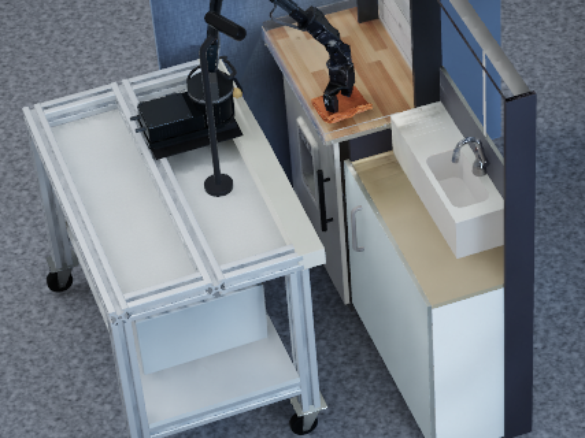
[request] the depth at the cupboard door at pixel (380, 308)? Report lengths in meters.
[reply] 4.58
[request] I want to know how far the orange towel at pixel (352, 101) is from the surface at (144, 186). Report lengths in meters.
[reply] 0.47
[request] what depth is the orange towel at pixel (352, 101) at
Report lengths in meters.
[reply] 4.52
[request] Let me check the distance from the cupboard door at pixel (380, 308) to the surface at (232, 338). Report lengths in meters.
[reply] 0.33
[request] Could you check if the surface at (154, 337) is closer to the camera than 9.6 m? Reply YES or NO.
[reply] YES
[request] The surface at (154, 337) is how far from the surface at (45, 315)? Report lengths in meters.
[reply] 0.55
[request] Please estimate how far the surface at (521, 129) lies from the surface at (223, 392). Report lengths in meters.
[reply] 0.89
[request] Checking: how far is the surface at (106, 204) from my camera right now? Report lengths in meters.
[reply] 4.42
